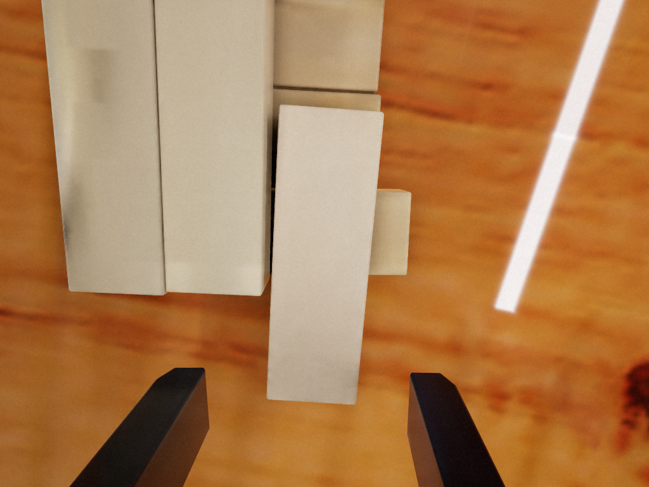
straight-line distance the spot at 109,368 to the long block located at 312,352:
9.7 cm
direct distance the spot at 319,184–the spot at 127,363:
11.3 cm
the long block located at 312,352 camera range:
9.6 cm
